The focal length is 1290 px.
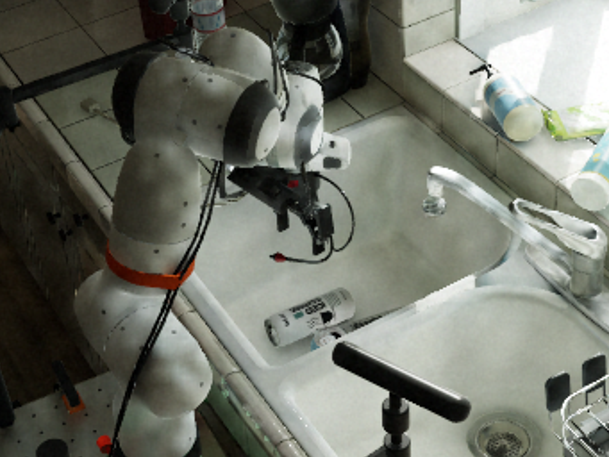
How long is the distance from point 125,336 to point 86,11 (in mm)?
1239

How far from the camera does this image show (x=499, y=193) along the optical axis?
218.1 centimetres

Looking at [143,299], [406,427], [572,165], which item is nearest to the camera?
[406,427]

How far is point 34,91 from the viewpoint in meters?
1.967

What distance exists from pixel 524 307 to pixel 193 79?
27.96 inches

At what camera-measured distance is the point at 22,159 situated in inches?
109.79

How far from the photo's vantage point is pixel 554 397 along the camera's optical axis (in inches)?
66.84

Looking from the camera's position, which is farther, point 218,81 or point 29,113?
point 29,113

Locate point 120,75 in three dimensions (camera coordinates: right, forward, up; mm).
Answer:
(-229, 1600, 190)

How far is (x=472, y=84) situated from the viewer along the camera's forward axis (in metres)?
2.268

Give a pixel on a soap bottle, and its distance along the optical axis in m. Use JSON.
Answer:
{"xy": [509, 95], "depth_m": 2.126}

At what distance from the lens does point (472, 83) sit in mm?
2272

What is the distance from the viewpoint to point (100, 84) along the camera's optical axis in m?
2.512

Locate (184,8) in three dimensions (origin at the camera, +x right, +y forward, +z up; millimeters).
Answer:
(-187, 2009, 345)

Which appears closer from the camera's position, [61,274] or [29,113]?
[29,113]

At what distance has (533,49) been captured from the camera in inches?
91.96

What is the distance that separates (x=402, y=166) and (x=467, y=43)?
0.254 meters

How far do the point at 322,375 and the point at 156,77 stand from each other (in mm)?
561
